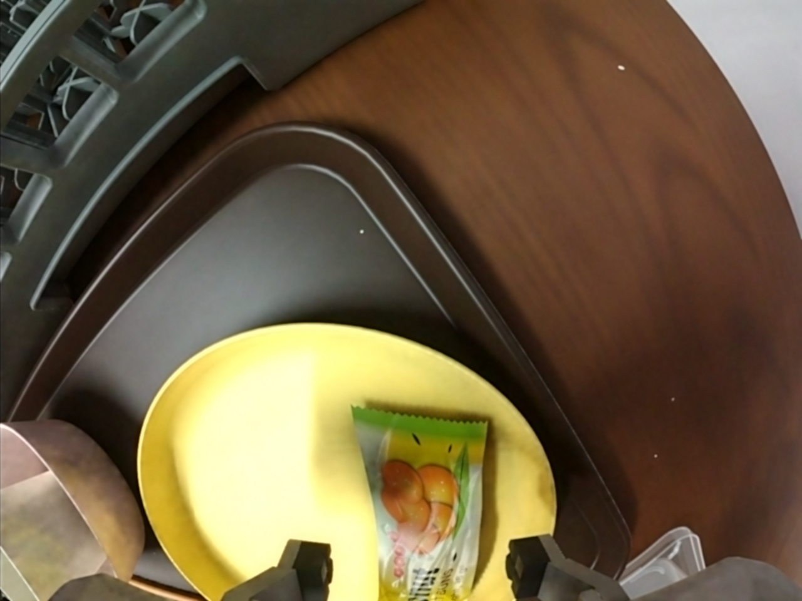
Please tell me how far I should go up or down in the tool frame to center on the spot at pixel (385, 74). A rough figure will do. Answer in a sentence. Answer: The gripper's vertical error to the spot at pixel (385, 74), expressed in its own frame, is 19 cm up.
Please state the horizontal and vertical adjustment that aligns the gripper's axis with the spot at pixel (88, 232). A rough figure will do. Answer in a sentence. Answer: Move the gripper 16 cm left and 12 cm up.
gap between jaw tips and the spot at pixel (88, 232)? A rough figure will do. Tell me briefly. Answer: Something like 21 cm.
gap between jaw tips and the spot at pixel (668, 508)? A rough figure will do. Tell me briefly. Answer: Something like 16 cm.
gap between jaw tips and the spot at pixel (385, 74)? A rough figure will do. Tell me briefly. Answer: Something like 19 cm.
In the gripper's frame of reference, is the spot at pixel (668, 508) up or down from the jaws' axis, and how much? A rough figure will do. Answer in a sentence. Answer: You'd move 4 cm down.
